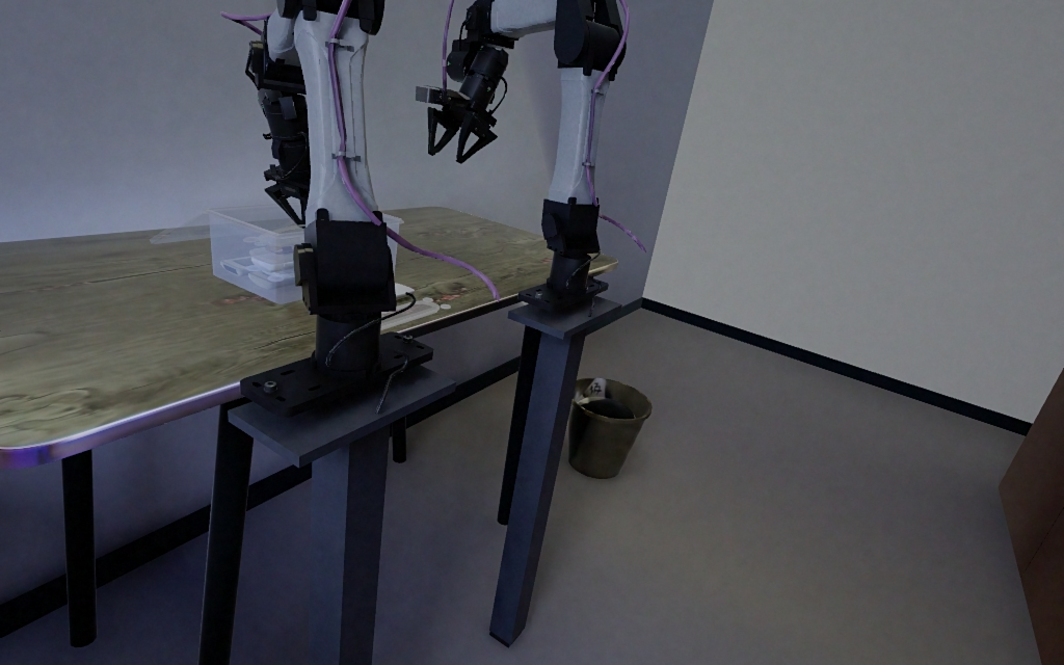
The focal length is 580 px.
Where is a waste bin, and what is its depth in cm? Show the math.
Position in the image: (605, 436)
Edge pixels: (597, 479), (616, 381)
Apparent span = sqrt((616 - 597)^2 + (479 - 381)^2) = 100 px
Actual span ≈ 32.7 cm
Distance from the camera = focal length * actual span / apparent span = 580 * 32.7 / 100 = 189.7 cm
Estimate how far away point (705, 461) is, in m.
2.034
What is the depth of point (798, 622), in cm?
141.8
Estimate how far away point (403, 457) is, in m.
1.752
